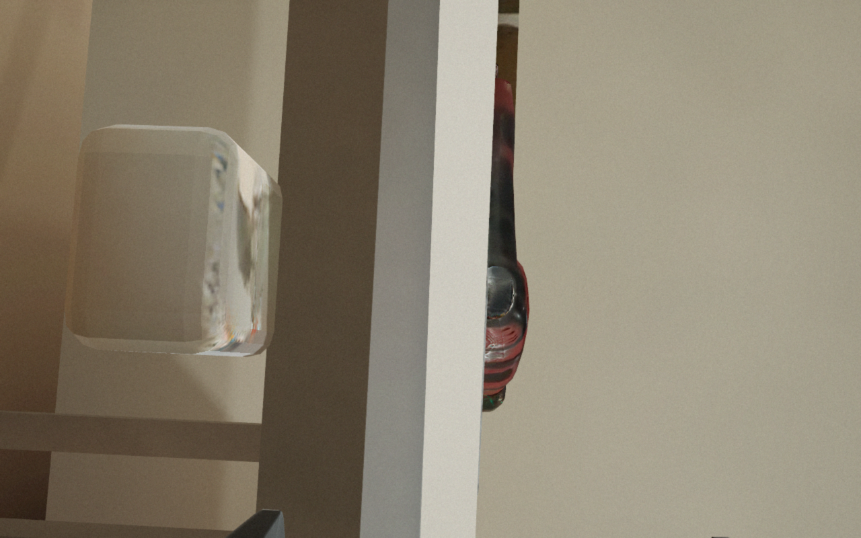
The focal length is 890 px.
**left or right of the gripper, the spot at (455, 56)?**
left

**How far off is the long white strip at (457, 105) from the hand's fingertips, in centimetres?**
16.1

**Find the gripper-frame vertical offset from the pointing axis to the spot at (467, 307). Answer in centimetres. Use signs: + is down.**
3.6

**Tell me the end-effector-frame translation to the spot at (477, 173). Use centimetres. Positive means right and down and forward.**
(-0.5, -0.1, 15.3)

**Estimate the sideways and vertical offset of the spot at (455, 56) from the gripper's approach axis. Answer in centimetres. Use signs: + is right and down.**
(-1.3, -3.2)

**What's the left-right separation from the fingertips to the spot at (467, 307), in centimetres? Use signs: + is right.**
-0.7

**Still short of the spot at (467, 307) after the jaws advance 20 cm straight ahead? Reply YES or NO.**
NO.

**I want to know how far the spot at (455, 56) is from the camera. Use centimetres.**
25.3

